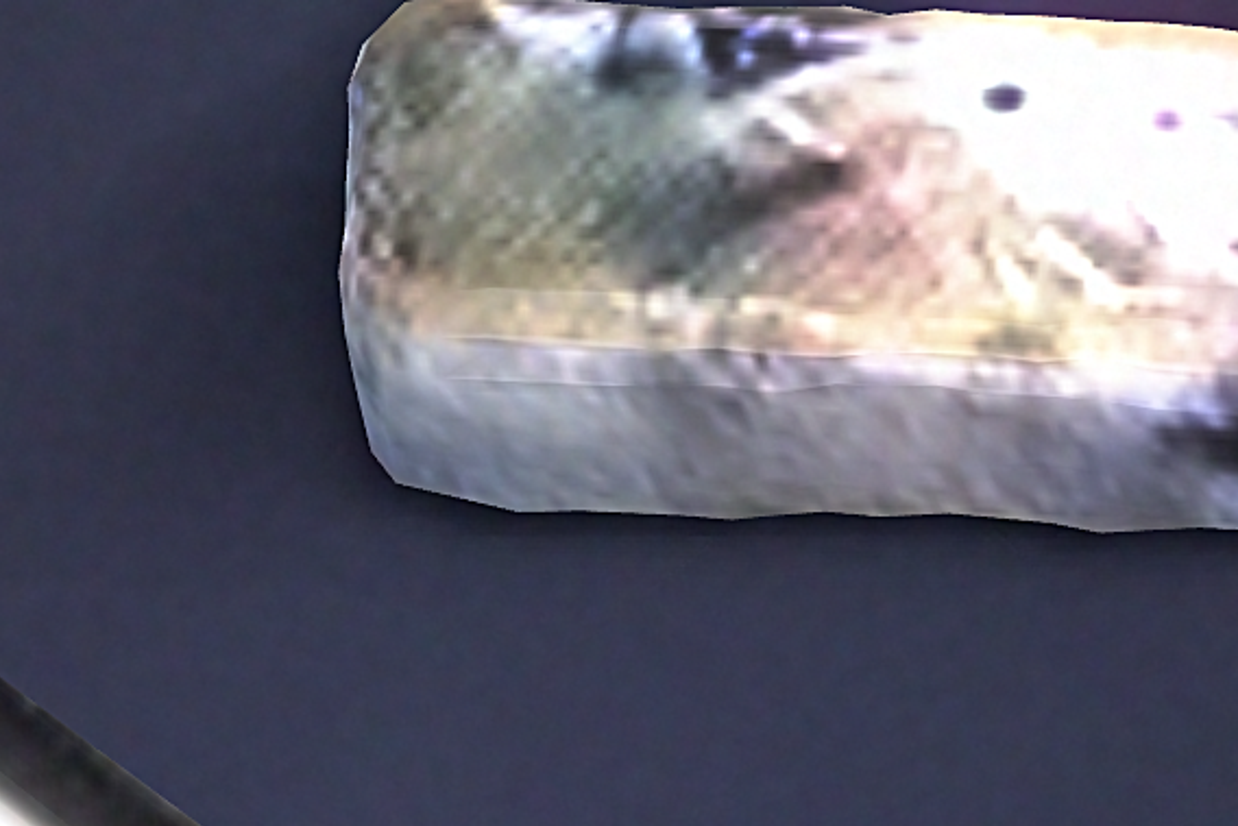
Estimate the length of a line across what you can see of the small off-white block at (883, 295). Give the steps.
True size ≈ 5.9 cm
Edges: (876, 516), (893, 15)
Apparent size = sqrt((893 - 876)^2 + (516 - 15)^2) = 501 px
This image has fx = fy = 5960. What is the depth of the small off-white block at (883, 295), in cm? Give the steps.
Distance from the camera = focal length * true size / apparent size = 5960 * 5.9 / 501 = 70.2 cm
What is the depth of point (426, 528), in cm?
71.5
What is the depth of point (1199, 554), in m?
0.710
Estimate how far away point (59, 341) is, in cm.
72.6
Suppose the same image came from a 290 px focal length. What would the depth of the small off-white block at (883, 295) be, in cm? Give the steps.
Distance from the camera = focal length * true size / apparent size = 290 * 5.9 / 501 = 3.4 cm
